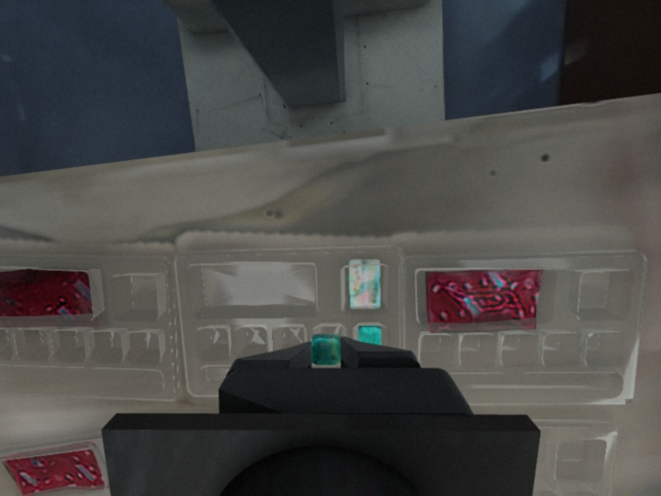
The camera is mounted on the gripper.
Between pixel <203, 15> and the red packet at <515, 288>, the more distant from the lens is pixel <203, 15>.
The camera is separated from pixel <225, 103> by 68 centimetres.
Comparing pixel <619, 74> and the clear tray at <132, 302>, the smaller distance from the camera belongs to the clear tray at <132, 302>.
